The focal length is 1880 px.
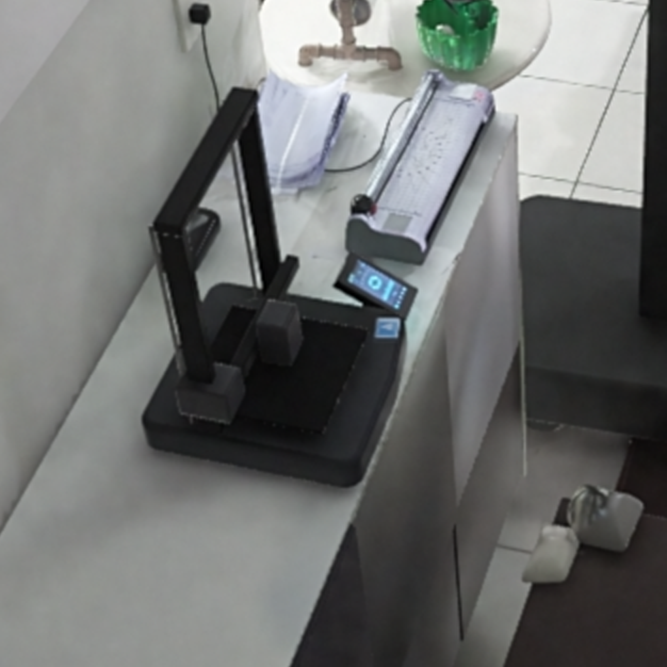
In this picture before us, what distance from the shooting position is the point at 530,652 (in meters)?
2.970

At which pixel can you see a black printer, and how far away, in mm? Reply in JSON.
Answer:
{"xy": [251, 370], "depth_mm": 2934}

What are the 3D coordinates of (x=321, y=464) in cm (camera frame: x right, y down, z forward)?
(-1.8, 19.7, 282.6)

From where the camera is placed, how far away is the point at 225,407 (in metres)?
2.796

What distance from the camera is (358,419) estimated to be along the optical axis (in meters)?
2.873

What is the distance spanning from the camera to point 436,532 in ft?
11.059

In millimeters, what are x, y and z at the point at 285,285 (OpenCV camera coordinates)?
(-76, -76, 2970)

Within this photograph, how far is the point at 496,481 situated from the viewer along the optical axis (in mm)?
3859

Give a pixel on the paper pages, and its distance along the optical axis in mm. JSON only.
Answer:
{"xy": [298, 136], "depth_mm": 3420}

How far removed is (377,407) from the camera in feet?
9.470

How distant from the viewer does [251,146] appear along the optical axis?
9.266 feet

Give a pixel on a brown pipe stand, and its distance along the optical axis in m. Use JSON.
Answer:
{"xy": [392, 57], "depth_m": 3.725}

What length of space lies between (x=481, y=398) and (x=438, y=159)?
0.532m

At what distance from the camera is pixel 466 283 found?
3289mm
